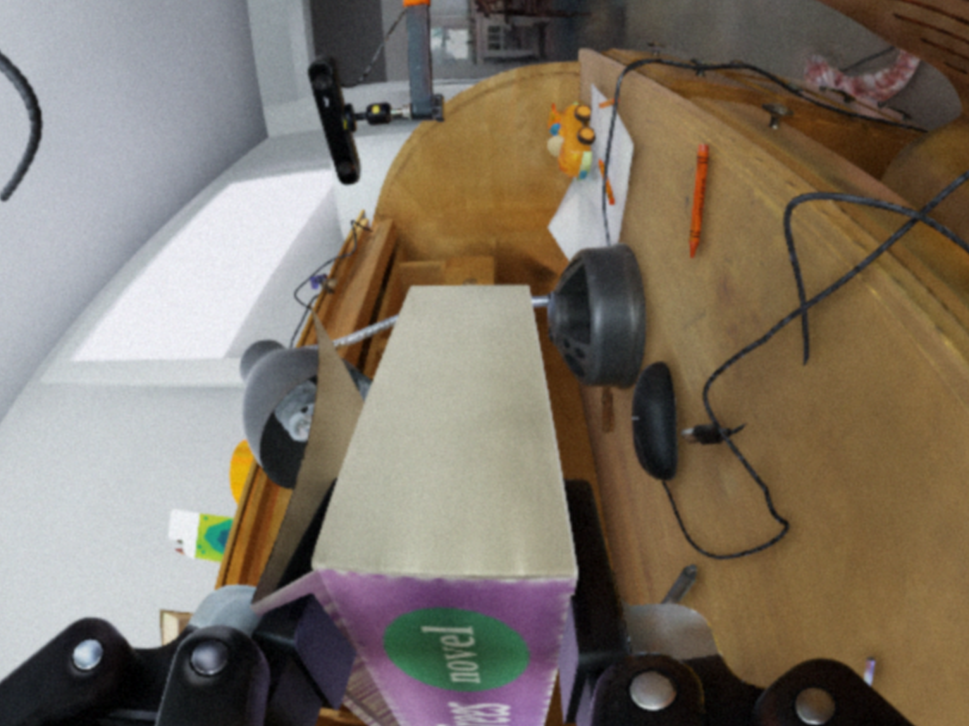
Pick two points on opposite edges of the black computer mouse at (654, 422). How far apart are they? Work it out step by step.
Actual size ~ 10.2 cm
Edge pixels: (654, 363), (654, 478)
Size in pixels = 478 - 363 = 115 px
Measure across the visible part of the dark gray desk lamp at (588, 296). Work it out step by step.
Actual size ~ 15.4 cm
Edge pixels: (588, 248), (588, 386)
Size in pixels = 386 - 248 = 138 px
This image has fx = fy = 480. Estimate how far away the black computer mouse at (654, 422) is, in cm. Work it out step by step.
Depth = focal length * actual size / size in pixels = 480 * 10.2 / 115 = 42.6 cm
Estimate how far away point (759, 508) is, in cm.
24.9
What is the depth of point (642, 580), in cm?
47.4
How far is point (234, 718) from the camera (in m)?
0.032
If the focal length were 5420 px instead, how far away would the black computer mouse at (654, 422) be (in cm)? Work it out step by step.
Depth = focal length * actual size / size in pixels = 5420 * 10.2 / 115 = 480.7 cm
